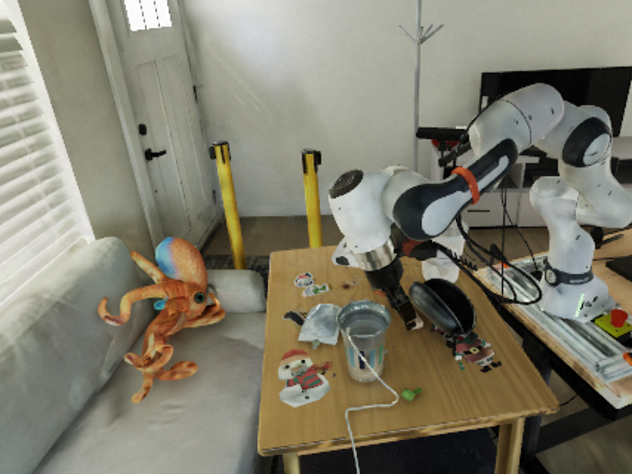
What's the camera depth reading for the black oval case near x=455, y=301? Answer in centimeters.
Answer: Approx. 94 centimeters.
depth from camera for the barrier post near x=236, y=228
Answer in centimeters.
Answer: Approx. 231 centimeters.
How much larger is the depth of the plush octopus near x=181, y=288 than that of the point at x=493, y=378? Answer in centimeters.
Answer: Approx. 94 centimeters.
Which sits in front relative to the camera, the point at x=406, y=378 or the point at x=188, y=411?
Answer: The point at x=406, y=378.
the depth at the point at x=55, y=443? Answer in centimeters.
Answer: Approx. 142 centimeters.
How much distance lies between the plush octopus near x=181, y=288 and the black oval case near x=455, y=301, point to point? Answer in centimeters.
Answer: Approx. 112 centimeters.
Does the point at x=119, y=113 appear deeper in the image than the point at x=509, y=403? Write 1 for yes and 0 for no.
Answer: 1
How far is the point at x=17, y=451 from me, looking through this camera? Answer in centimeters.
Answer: Approx. 126 centimeters.
